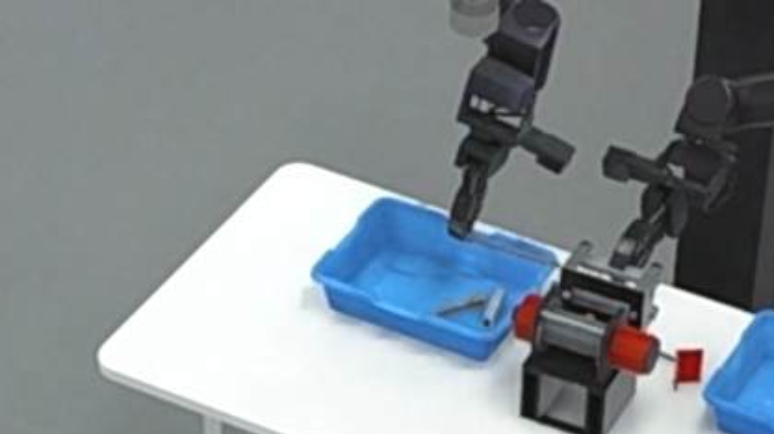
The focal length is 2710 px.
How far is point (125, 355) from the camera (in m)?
4.037
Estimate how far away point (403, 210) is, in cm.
422.5
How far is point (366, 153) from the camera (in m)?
5.729
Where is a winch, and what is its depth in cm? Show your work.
Pixel: (561, 323)
Edge pixels: (556, 430), (603, 277)
Span in the image = √((603 − 556)² + (430 − 277)²) = 160 px
Actual span ≈ 23.3 cm
Depth = focal length × actual span ÷ span in the image = 2710 × 23.3 ÷ 160 = 394.6 cm
